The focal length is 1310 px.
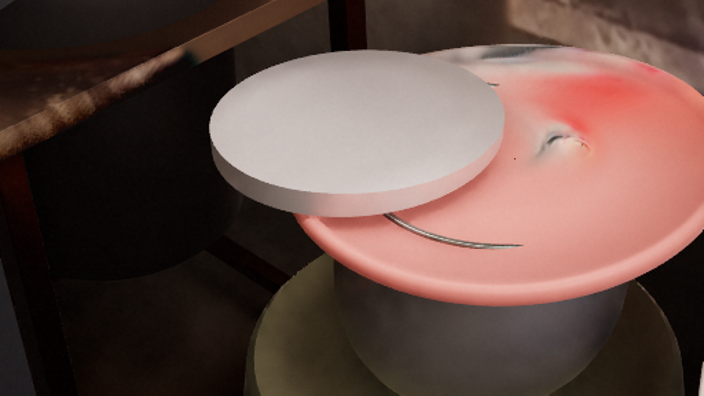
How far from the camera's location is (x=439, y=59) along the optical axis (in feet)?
3.607

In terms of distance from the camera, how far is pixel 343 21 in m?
1.422

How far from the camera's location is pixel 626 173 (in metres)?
0.972

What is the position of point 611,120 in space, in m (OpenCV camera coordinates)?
(0.204, -0.061, 1.032)

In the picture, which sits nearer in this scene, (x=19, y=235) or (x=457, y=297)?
(x=457, y=297)

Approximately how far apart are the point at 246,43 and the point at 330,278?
96.9 centimetres

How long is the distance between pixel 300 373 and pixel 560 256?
0.988 ft

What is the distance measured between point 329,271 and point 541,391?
0.287 m

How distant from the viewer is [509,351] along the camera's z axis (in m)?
0.956

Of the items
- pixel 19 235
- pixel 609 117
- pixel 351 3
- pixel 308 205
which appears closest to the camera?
pixel 308 205

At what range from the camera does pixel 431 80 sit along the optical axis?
1047 mm

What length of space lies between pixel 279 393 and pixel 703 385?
1.310 ft

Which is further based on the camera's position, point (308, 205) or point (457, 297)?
point (308, 205)

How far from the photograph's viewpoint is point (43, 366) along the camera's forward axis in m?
1.298

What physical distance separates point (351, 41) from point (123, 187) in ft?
0.969

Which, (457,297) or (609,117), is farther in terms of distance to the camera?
(609,117)

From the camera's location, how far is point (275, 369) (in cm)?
111.8

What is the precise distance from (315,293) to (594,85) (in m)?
0.317

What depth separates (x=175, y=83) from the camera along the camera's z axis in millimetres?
1383

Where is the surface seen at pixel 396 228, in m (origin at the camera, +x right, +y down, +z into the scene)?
(0.032, 0.022, 0.941)

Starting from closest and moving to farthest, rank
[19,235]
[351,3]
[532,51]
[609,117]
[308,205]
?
[308,205] < [609,117] < [532,51] < [19,235] < [351,3]

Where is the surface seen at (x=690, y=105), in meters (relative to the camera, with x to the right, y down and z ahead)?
(0.268, -0.073, 1.036)

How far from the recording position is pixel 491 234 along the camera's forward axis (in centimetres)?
92.9
